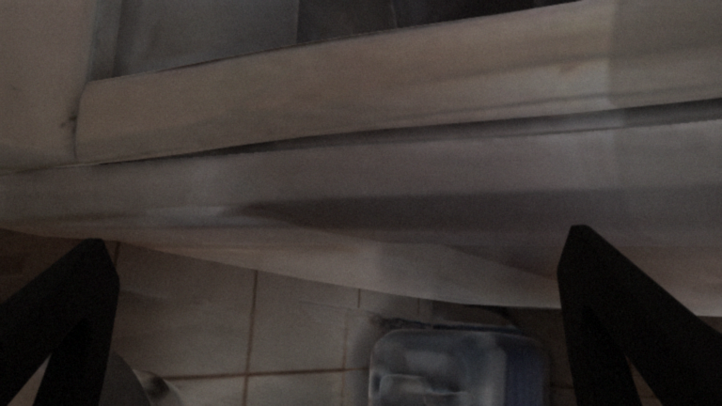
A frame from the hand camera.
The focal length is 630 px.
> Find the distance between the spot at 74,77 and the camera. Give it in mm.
Around 327 mm.
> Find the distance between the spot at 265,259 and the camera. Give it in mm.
Around 518 mm.
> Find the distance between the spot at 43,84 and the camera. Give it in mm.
Around 329 mm.
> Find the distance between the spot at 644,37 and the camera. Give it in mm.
Around 198 mm.
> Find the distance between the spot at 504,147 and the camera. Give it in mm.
Around 222 mm.
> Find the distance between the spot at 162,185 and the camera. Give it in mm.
Around 305 mm.
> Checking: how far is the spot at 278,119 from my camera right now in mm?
Around 258 mm.
